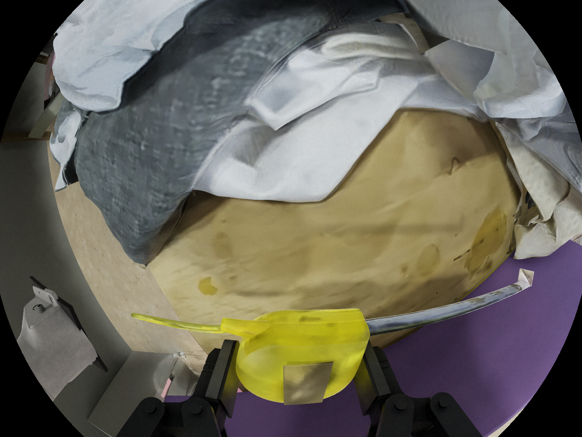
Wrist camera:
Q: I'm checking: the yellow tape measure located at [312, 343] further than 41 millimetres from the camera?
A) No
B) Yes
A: B
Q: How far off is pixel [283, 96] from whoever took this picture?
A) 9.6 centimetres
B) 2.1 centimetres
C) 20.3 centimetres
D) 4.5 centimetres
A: A
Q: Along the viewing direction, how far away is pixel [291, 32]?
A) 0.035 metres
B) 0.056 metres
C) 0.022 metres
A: B
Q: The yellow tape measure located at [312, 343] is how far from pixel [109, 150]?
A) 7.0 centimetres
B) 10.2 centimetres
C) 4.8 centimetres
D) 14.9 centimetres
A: D
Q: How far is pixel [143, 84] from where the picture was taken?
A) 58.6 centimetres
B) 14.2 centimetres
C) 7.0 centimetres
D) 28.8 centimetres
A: C
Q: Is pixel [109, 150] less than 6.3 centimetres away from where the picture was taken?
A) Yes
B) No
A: B
